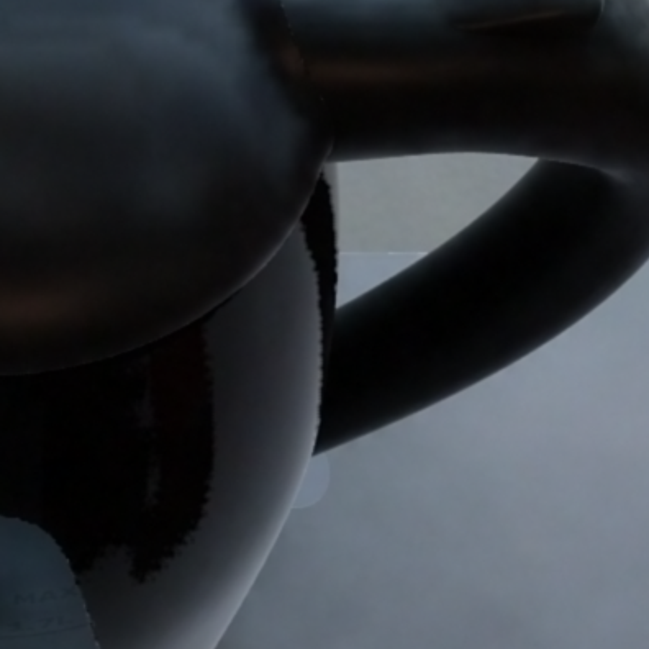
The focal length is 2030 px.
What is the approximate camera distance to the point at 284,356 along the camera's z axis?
32.2 centimetres

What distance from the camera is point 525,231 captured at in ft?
1.305

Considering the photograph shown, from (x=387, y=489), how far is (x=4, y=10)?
25.8 centimetres

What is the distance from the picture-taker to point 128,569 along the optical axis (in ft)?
1.070

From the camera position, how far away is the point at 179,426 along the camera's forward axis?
0.305 meters

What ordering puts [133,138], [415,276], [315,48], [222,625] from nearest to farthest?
[133,138], [315,48], [222,625], [415,276]

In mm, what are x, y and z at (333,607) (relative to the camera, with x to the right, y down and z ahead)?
(2, 69, 499)

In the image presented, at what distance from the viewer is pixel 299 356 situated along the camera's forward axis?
32.9 cm

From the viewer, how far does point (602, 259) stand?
1.265ft

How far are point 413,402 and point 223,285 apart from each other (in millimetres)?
148

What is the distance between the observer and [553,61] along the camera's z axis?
1.046 ft

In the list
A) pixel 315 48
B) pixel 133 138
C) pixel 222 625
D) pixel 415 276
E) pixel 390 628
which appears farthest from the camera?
pixel 390 628

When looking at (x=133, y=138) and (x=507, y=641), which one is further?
(x=507, y=641)

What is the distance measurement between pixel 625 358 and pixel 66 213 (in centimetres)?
30.9

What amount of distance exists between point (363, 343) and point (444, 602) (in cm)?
10.4

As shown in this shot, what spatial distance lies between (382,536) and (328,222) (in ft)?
0.655

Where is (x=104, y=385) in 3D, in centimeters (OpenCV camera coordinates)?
(-3.1, 0.9, 28.6)

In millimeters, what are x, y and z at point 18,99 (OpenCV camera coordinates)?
(-42, -31, 279)

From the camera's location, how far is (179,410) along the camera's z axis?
30.2cm

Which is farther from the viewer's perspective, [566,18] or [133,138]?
[566,18]

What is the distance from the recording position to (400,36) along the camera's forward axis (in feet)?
1.013

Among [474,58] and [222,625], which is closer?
[474,58]

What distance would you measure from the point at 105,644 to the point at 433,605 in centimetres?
17.7
